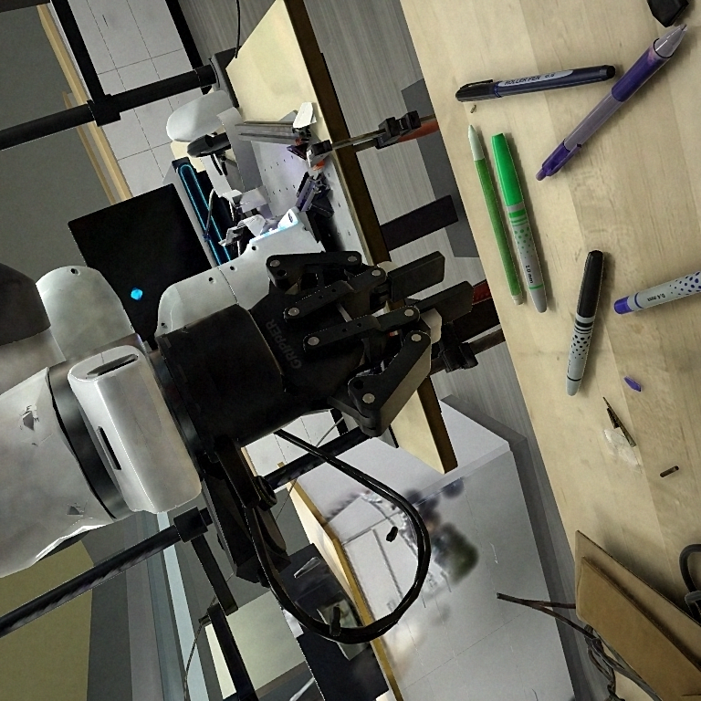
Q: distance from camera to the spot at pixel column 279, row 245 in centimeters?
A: Roughly 90.9 centimetres.
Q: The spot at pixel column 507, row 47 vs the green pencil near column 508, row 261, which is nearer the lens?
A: Going with the spot at pixel column 507, row 47.
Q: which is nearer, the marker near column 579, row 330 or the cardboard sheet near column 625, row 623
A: The marker.
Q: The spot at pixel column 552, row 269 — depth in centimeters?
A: Close to 47.3 centimetres.
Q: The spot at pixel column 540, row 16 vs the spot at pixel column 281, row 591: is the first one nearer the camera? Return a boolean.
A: false
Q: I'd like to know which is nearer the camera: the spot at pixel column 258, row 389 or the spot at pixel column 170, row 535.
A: The spot at pixel column 258, row 389 is closest.
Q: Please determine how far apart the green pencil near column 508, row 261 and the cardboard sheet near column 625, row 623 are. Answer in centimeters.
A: My estimate is 31.1 centimetres.
